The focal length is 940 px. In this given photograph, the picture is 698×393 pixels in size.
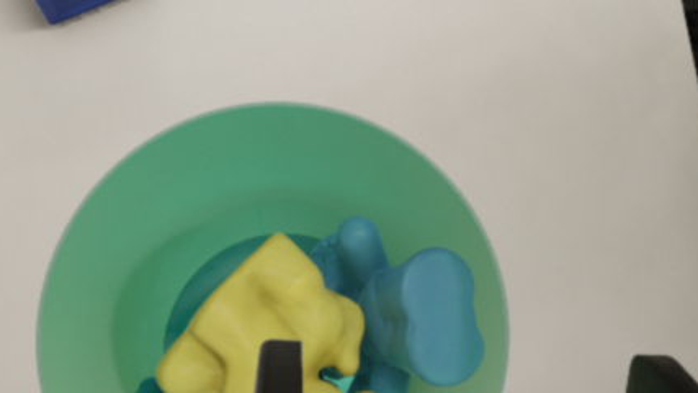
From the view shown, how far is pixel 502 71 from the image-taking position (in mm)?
418

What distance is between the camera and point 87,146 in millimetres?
405

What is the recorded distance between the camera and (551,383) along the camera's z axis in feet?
1.248

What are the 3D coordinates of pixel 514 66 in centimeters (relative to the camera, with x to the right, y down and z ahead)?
(7.2, -5.7, 41.8)

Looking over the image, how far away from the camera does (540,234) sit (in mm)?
397

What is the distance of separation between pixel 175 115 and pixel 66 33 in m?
0.064

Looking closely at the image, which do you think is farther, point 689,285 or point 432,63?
point 432,63

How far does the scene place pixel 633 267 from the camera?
394mm

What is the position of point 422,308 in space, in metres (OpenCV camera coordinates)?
(0.024, 0.036, 0.304)

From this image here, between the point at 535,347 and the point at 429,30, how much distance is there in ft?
0.478

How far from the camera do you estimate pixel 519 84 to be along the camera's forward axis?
0.416m

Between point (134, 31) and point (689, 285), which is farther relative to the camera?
point (134, 31)

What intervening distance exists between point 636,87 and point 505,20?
0.064m

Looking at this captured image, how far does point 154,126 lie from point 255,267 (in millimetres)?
124

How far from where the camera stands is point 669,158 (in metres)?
0.408

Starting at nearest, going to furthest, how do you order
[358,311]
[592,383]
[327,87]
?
1. [358,311]
2. [592,383]
3. [327,87]

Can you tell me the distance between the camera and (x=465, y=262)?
1.034ft

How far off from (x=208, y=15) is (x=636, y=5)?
190 millimetres

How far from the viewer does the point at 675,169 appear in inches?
16.00

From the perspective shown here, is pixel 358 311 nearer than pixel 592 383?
Yes

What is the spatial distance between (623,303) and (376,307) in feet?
0.404

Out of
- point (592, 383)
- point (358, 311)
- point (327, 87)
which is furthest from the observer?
point (327, 87)

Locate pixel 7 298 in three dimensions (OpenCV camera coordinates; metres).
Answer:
(-0.142, 0.042, 0.385)
